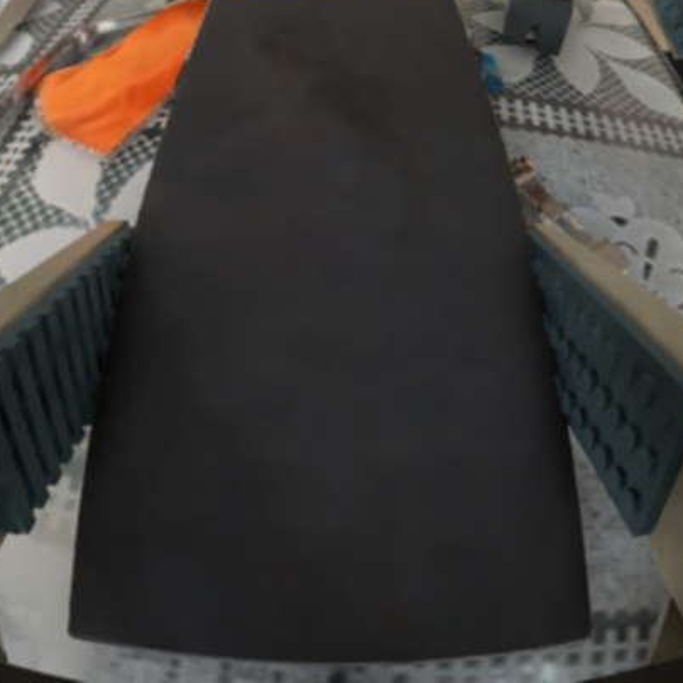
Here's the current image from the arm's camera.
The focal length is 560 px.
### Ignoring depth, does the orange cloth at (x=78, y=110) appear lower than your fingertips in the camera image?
No.

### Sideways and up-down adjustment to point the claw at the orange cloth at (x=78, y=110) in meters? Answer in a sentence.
Aligning the claw with the orange cloth at (x=78, y=110) in the gripper's own frame takes 0.087 metres left and 0.027 metres up.

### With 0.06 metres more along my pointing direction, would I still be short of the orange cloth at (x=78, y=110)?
yes

